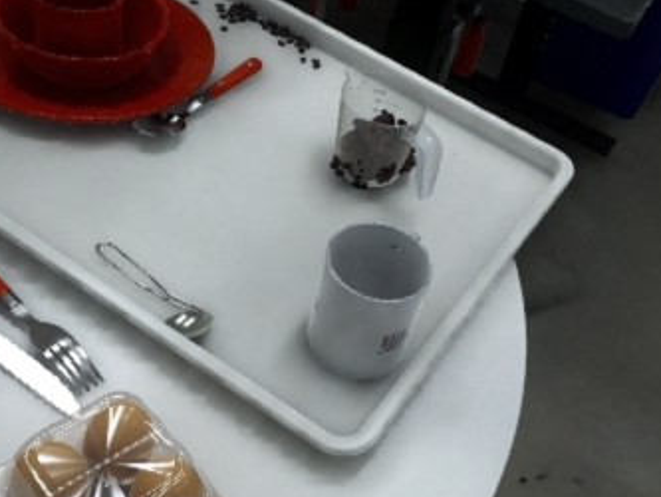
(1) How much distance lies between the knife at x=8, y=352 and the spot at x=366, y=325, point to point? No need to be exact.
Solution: The Euclidean distance from the knife at x=8, y=352 to the spot at x=366, y=325 measures 26 centimetres.
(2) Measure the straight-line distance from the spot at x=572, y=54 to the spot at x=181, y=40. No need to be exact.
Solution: The distance of the spot at x=572, y=54 from the spot at x=181, y=40 is about 160 centimetres.
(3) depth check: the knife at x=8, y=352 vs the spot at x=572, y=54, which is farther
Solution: As for the knife at x=8, y=352 and the spot at x=572, y=54, the farther away is the spot at x=572, y=54.
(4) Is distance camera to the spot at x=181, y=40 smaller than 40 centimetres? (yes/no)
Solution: no
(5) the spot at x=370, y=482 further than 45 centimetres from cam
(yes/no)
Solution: yes
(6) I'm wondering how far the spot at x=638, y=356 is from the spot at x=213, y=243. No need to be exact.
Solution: The Euclidean distance from the spot at x=213, y=243 to the spot at x=638, y=356 measures 125 centimetres.
